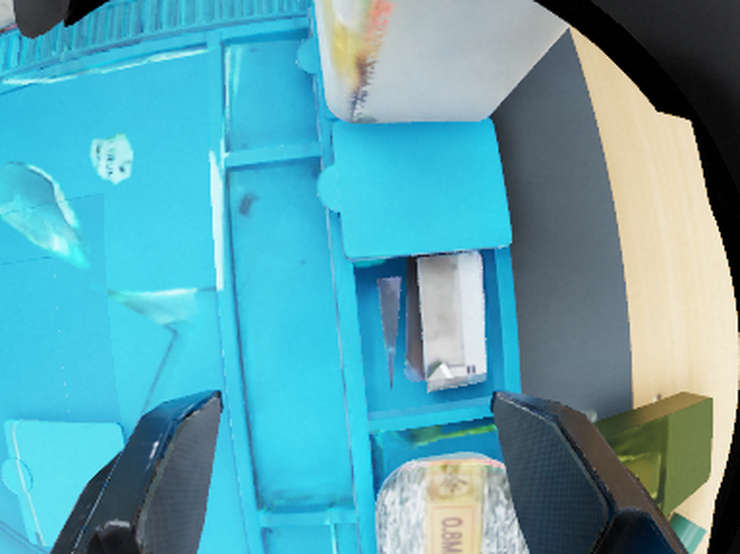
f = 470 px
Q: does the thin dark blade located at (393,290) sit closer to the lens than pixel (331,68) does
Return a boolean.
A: false
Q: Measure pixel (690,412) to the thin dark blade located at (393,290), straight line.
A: 4.4 inches
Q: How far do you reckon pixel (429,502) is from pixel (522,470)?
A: 1.4 inches
